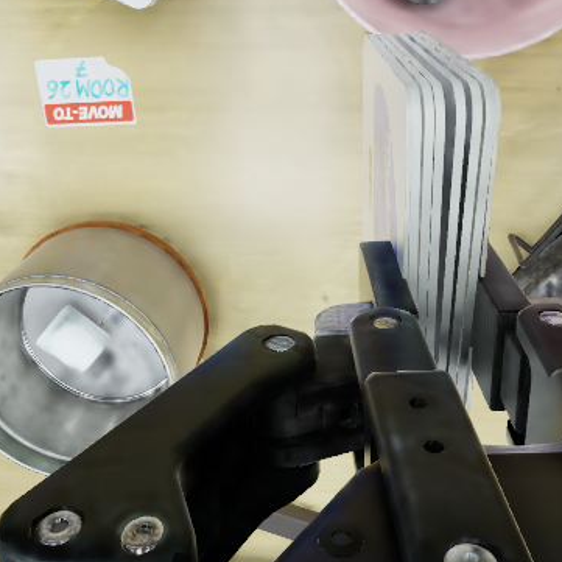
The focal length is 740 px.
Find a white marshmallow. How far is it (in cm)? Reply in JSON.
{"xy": [83, 335], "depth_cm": 39.6}
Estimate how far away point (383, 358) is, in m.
0.114
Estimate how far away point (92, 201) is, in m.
0.416
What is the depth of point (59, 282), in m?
0.340
